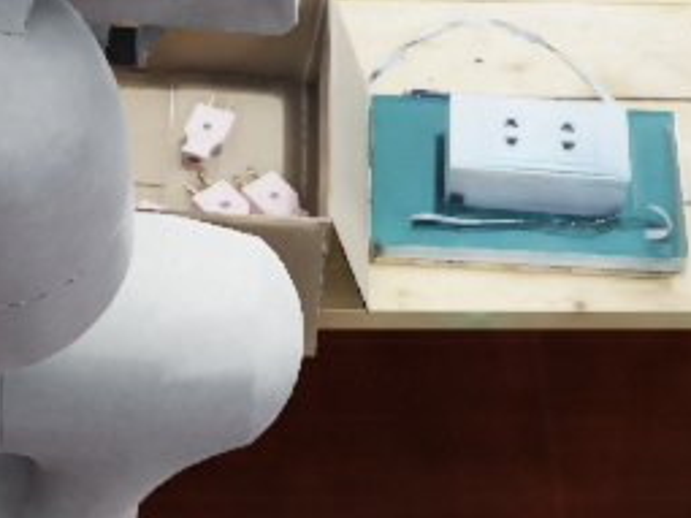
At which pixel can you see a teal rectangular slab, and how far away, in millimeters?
(405, 117), 1670 millimeters

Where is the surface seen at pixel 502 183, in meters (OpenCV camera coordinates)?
(0.102, -0.049, 1.604)

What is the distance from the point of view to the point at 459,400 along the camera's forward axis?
2.221m

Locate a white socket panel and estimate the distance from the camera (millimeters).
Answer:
(494, 139), 1611 millimeters

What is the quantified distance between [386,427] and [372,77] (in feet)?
1.841

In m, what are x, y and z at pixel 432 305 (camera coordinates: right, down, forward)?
(0.056, 0.030, 1.589)

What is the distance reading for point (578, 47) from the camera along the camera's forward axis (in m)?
1.743

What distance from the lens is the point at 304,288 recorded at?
152.2 centimetres

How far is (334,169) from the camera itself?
1534 mm

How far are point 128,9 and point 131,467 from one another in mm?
382

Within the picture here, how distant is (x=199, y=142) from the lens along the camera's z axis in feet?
5.361

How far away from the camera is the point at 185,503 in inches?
84.03

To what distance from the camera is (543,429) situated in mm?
2208

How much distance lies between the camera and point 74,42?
2.787 feet

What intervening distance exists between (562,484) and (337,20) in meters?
0.688
